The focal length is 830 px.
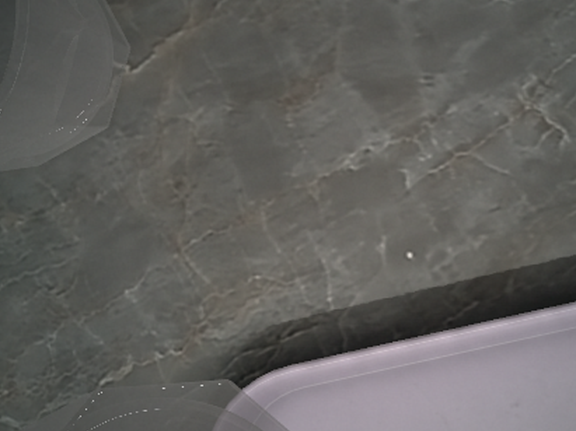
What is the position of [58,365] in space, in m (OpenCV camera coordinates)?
(-0.073, 0.048, 0.269)

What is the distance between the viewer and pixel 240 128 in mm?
256

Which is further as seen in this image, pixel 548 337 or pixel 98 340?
pixel 98 340

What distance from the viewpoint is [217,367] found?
26.2 cm

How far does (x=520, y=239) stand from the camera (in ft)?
0.812

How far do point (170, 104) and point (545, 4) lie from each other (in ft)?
0.387

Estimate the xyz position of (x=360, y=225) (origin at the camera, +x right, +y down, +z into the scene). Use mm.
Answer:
(22, 3, 253)

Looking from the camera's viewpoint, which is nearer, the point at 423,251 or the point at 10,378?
the point at 423,251

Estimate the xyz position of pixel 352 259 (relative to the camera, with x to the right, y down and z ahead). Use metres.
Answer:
(0.020, 0.014, 0.254)

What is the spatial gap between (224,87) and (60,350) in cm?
9.9

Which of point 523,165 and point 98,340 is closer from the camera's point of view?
point 523,165

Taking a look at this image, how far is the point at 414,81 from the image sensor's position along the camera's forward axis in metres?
0.248

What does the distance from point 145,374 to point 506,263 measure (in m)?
0.118

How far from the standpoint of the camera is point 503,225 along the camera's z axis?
248 mm

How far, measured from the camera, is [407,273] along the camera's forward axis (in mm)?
253

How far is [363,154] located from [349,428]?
8.5 centimetres

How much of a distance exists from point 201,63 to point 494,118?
91 millimetres

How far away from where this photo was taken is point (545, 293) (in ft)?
0.812

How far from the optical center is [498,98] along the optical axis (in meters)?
0.245

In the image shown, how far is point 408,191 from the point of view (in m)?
0.251

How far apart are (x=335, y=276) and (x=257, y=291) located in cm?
2.5
